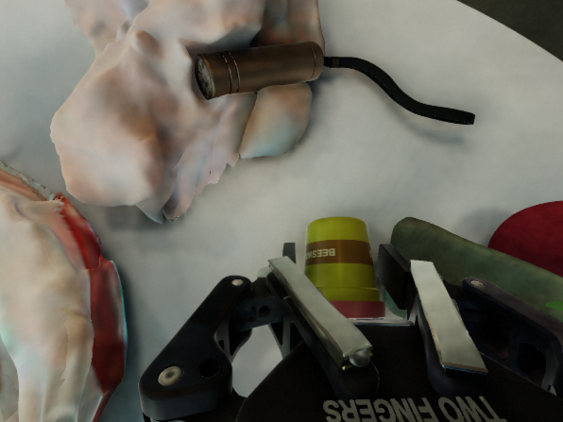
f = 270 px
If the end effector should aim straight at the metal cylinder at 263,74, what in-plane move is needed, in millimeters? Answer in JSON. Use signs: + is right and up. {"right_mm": -46, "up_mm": 110}
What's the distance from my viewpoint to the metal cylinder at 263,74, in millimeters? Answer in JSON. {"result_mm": 169}
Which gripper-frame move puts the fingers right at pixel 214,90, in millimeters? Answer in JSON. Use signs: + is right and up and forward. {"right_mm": -73, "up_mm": 98, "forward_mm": 15}
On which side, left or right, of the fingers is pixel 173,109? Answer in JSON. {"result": "left"}
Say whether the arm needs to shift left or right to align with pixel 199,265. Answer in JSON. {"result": "left"}
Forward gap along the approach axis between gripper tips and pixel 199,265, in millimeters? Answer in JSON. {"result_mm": 11}
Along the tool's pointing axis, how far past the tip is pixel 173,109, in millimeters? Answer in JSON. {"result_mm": 9}
